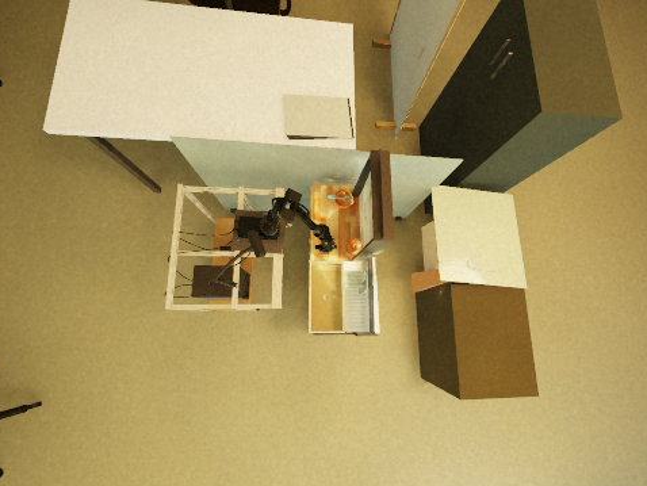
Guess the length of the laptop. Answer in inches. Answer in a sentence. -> I'd put the laptop at 12.1 inches.
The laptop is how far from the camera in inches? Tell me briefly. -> About 45.8 inches.
